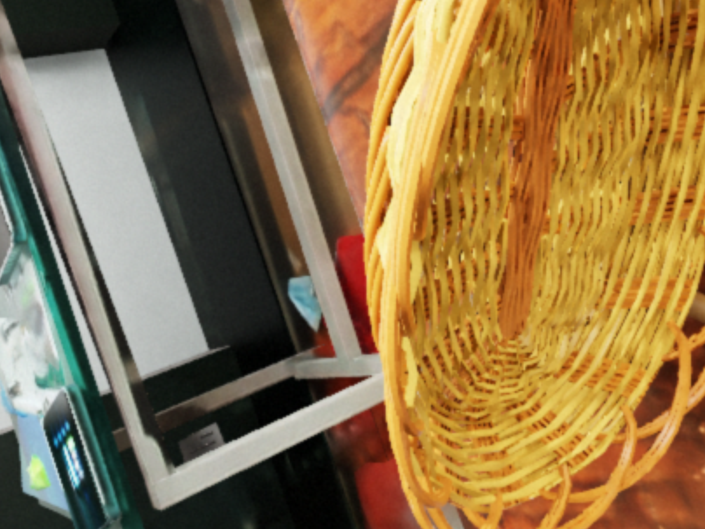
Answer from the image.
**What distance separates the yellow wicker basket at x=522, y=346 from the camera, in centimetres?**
Around 24.0 cm.

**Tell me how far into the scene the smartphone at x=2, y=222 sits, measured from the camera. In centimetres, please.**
95.2 cm, roughly.

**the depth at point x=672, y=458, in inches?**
Around 11.6 in.

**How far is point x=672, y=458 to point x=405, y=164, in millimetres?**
Somewhere around 216 mm.

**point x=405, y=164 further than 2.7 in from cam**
Yes

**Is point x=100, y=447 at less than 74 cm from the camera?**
No

